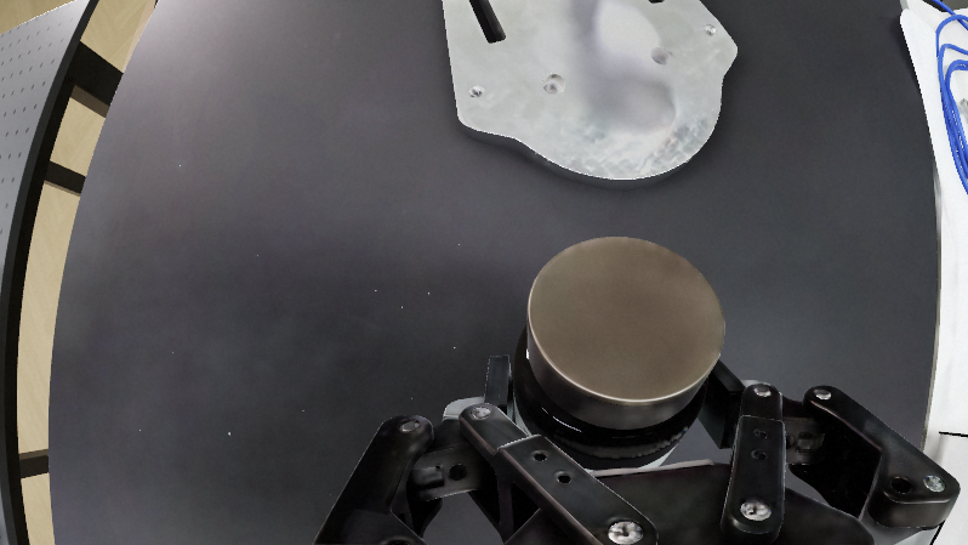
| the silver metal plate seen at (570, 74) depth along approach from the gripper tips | 127 millimeters |
